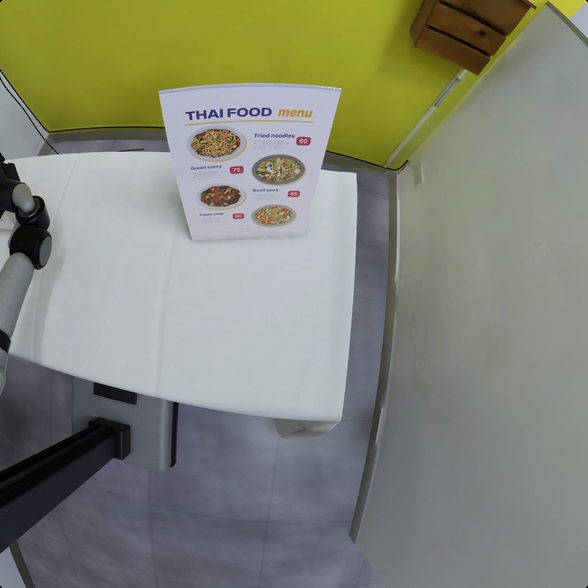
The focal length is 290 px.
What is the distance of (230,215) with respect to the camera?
456 mm

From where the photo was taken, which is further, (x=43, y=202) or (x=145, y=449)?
(x=145, y=449)

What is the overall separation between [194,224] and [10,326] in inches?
13.49

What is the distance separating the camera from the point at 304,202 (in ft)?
1.48

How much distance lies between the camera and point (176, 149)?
0.32 metres

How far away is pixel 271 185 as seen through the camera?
0.41m

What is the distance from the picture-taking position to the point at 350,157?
4.446 ft

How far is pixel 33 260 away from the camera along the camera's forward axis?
29.9 centimetres

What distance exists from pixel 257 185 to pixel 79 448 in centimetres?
86.3

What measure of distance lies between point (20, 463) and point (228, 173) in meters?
0.82

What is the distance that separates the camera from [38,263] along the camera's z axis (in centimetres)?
31.3

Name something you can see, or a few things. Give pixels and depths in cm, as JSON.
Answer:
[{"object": "white thai food menu stand", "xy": [278, 130], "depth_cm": 31.9}]

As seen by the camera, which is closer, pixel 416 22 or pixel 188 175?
pixel 188 175

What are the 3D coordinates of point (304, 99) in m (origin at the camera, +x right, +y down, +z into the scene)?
(0.012, -0.228, 0.281)

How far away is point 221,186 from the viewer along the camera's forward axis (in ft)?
1.29

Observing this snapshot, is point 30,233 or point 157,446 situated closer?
point 30,233

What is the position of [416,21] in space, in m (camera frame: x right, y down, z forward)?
(0.378, -0.844, 0.536)

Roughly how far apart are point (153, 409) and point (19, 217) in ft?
2.83
